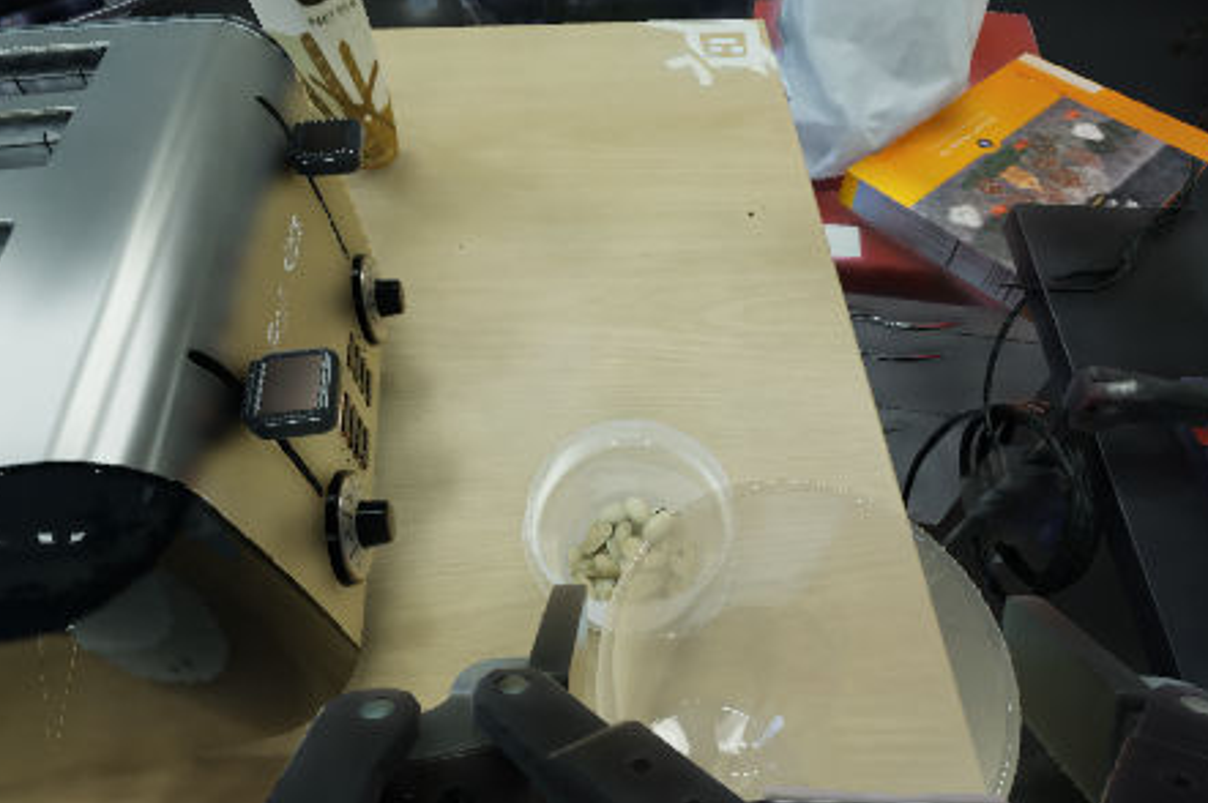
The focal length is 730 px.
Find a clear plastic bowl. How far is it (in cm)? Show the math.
Location: (629, 454)
Edges: (522, 539), (688, 436)
Size in the image = sqrt((688 - 522)^2 + (539 - 436)^2) = 195 px
Real size: about 8.6 cm
Distance = focal length * real size / size in the image = 730 * 8.6 / 195 = 32.2 cm
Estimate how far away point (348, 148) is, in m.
0.318
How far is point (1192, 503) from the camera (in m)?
0.350
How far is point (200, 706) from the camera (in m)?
0.260
